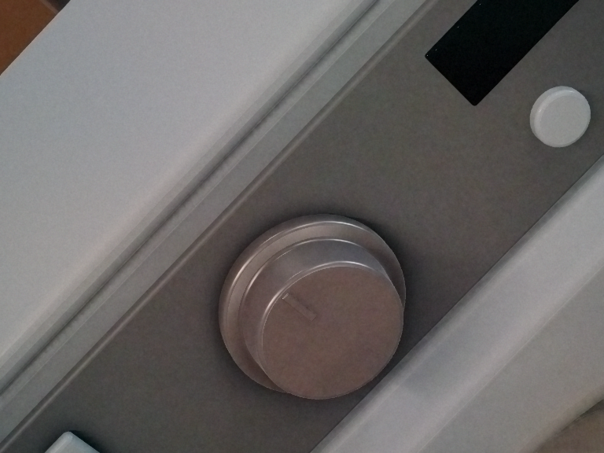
**Quick check: the washing machine dial at column 331, row 271 wider than 10 centimeters? (yes/no)**
no

